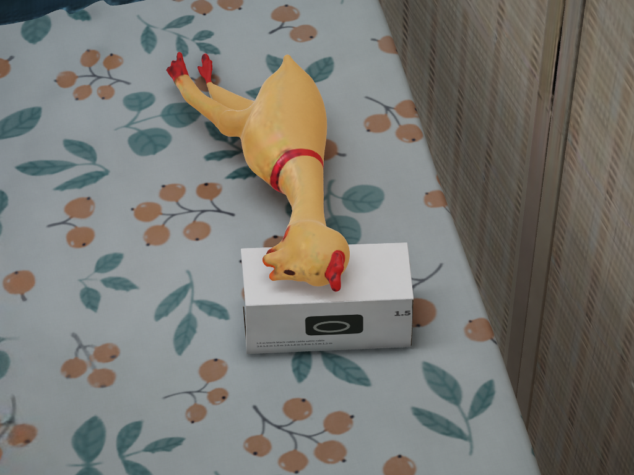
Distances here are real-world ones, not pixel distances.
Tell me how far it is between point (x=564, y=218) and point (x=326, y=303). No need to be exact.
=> 0.4m
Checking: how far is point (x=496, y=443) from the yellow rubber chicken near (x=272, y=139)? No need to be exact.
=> 0.3m
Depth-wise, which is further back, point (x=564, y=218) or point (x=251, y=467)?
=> point (x=564, y=218)
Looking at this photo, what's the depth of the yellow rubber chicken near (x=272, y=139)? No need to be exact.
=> 1.5m
